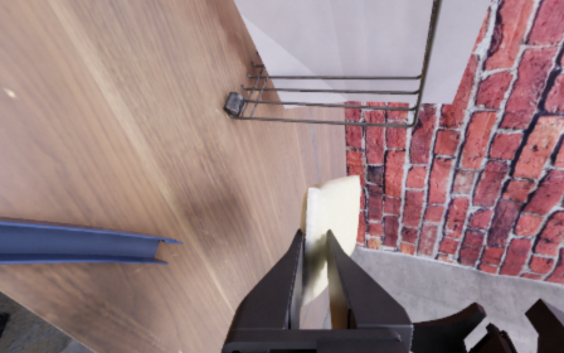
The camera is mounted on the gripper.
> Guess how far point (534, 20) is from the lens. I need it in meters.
It's roughly 0.468 m from the lens.
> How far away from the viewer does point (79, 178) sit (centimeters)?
The camera is 18.9 cm from point (79, 178).
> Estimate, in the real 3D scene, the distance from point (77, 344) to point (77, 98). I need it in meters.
About 1.201 m.
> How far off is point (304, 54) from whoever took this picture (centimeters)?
Looks like 28.4 cm.
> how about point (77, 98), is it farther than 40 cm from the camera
no
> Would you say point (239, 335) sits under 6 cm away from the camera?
no
